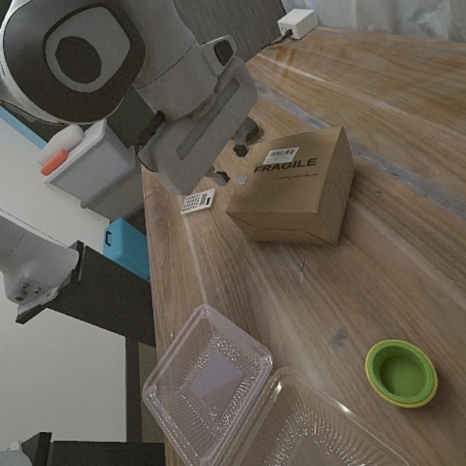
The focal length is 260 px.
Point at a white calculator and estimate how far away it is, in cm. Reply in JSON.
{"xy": [209, 195], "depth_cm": 60.1}
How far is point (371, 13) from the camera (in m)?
0.62
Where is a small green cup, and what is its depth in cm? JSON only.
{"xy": [416, 384], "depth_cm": 25.1}
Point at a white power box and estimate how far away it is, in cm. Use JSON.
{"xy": [304, 24], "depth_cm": 82.2}
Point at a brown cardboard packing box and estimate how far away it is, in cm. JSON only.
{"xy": [277, 199], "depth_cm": 36.6}
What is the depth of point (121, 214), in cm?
210.9
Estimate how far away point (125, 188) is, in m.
1.97
